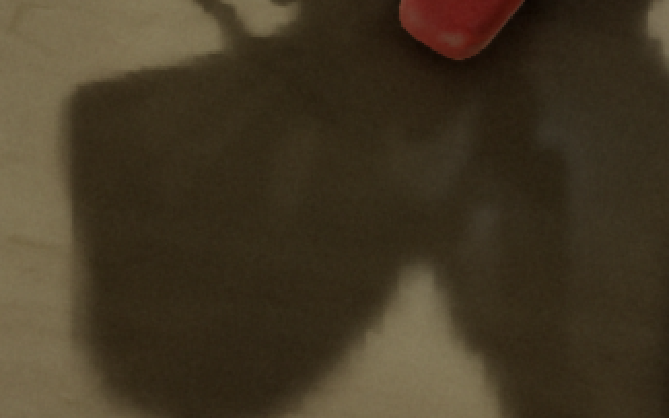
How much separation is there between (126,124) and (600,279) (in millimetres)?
178

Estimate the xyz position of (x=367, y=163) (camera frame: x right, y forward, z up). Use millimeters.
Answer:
(11, 293, 16)

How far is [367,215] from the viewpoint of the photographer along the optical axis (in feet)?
0.945

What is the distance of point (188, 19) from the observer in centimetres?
30.1

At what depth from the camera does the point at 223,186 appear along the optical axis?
0.285 metres

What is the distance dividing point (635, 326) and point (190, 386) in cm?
15.5

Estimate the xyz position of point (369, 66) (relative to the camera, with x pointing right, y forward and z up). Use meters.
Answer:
(0.012, 0.303, 0.053)

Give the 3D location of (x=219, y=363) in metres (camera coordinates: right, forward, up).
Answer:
(-0.040, 0.269, -0.053)

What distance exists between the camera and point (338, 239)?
11.21 inches

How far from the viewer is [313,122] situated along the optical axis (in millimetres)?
295

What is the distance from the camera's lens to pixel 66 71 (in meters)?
0.291

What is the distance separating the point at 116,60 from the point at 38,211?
2.53 inches

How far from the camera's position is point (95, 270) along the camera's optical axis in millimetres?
272

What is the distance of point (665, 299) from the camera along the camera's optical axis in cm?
29.2

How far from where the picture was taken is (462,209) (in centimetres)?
29.2
